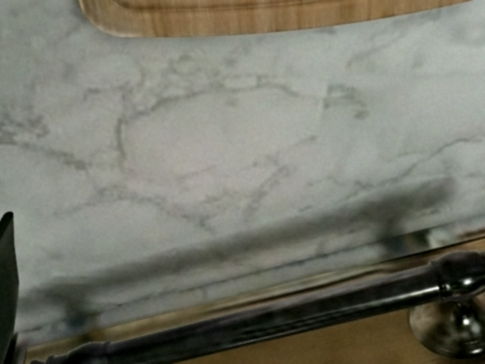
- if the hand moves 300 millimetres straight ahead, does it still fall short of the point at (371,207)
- No
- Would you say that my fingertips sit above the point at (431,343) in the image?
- Yes
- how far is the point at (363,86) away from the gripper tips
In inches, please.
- Around 11.2 inches
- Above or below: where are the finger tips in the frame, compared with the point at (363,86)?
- Below
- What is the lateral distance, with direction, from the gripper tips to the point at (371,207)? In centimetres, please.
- 10.8 centimetres right
